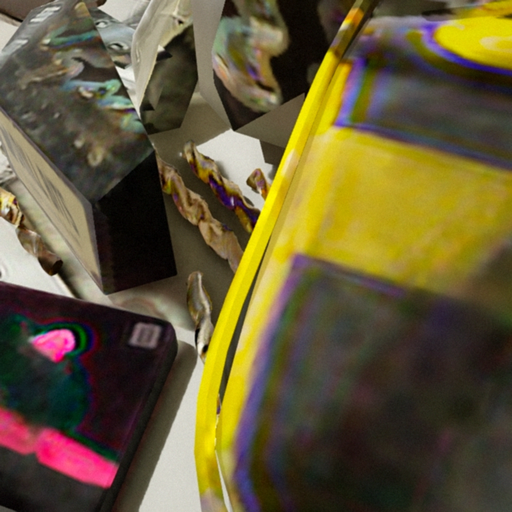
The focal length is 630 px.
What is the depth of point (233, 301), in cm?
10.0
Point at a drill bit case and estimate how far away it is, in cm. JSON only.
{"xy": [60, 115], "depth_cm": 19.5}
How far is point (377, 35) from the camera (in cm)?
12.5
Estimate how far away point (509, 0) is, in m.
0.13
